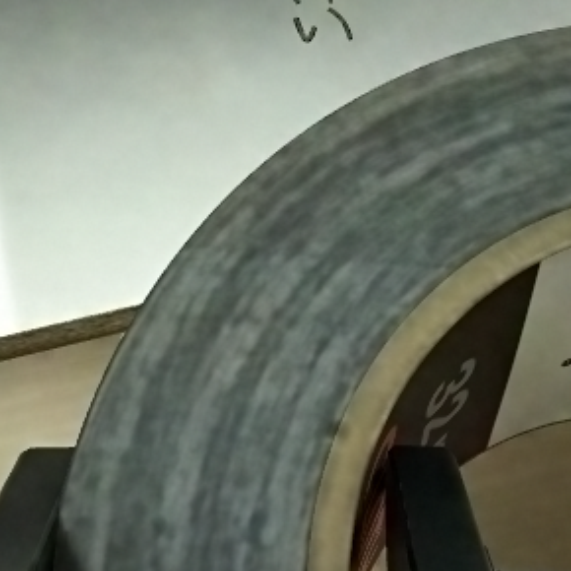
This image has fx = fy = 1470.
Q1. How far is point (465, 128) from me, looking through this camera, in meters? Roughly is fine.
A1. Somewhere near 0.15 m.

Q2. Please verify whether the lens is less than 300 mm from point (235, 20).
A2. No.

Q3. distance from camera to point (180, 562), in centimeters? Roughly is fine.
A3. I'd say 13 cm.

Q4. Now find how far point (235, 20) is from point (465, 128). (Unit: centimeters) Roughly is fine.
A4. ~24 cm

